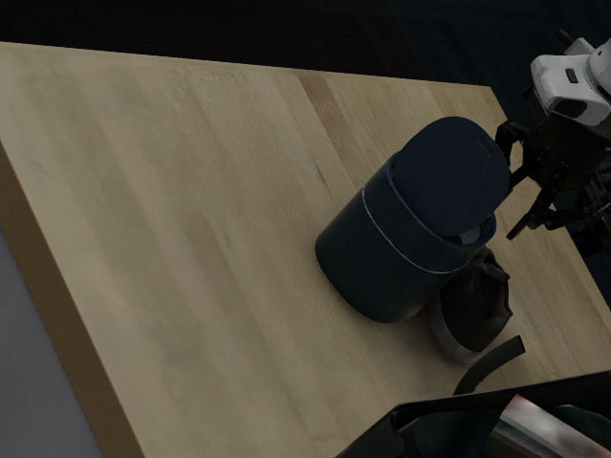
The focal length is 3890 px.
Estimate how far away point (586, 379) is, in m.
3.776
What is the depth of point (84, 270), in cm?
393.6
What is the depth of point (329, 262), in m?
4.154
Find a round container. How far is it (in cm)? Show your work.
Pixel: (381, 266)
Opposite edges: (329, 223), (428, 301)
Size in the image = √((428 − 329)² + (301 − 223)²) = 126 px
Real size ≈ 13.5 cm
Depth = focal length × real size ÷ size in the image = 3890 × 13.5 ÷ 126 = 416.8 cm
